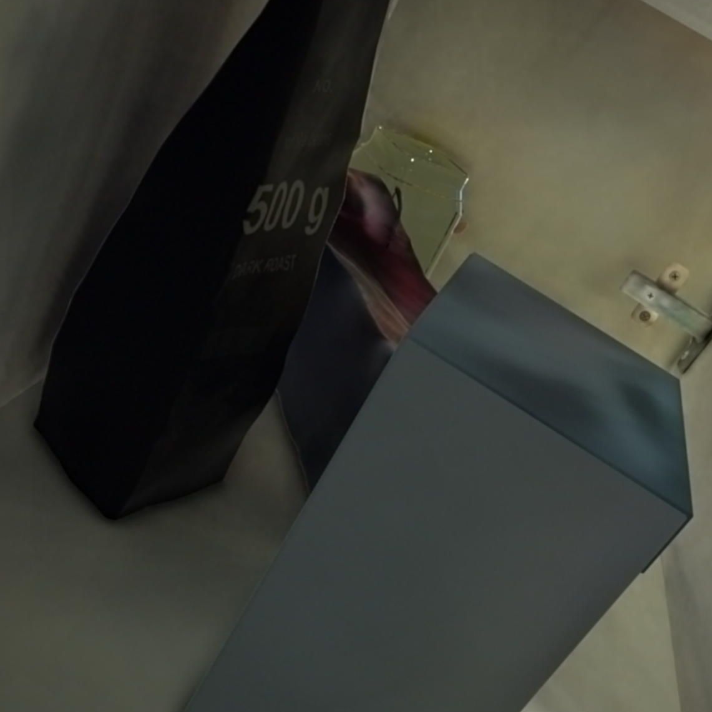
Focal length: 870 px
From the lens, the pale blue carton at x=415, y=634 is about 199 millimetres away.
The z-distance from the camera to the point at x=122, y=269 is 262 millimetres.
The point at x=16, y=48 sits 193 millimetres from the camera.
